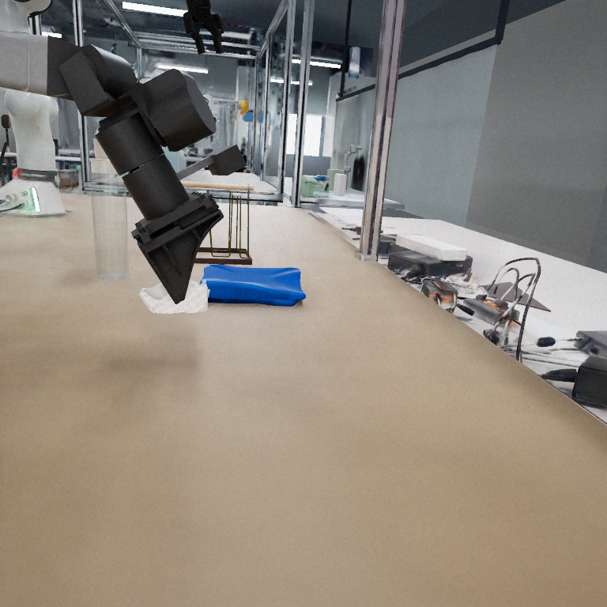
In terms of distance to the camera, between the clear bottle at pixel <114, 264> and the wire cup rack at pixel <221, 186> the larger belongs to the wire cup rack.
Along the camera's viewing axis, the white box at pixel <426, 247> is 126 centimeters out.
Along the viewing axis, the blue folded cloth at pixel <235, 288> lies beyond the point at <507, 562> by 49 centimeters.
